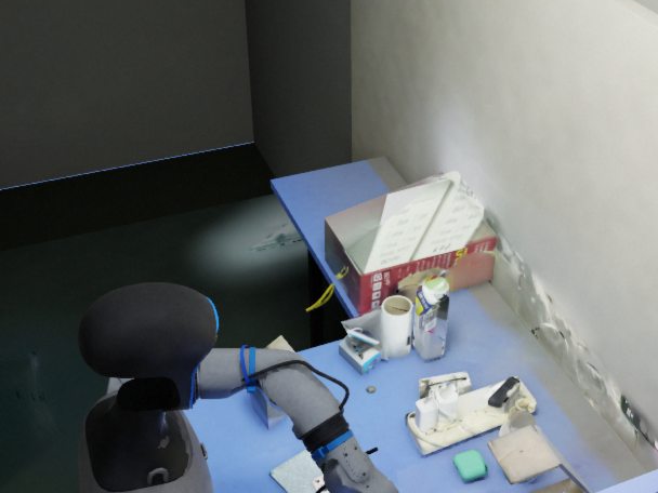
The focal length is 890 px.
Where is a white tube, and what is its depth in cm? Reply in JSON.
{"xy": [398, 308], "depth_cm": 165.0}
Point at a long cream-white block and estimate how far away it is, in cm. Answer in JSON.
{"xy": [462, 415], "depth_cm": 149.9}
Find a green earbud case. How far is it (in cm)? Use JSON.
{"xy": [468, 470], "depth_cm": 141.4}
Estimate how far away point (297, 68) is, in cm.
291.7
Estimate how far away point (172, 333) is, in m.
0.912
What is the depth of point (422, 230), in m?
1.783
